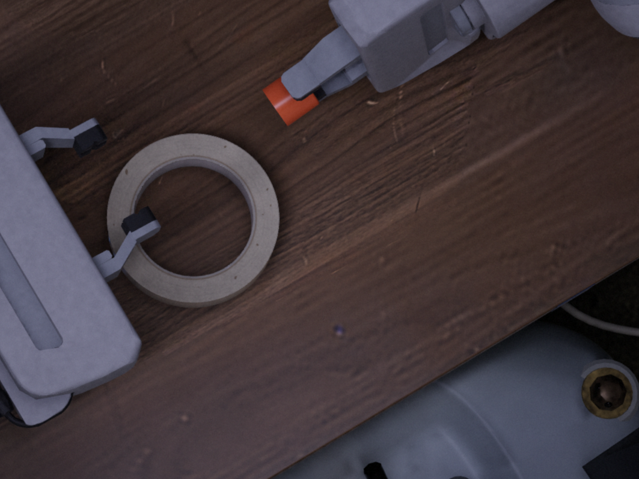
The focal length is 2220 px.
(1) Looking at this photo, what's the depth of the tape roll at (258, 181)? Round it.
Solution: Roughly 1.5 m.
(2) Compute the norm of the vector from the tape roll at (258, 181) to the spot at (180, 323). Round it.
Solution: Roughly 0.1 m.
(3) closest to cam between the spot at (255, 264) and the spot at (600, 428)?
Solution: The spot at (255, 264).
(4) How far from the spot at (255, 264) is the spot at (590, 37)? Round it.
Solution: Roughly 0.3 m.
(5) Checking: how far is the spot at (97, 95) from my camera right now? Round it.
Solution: Roughly 1.5 m.
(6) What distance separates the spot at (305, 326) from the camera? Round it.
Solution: Roughly 1.5 m.
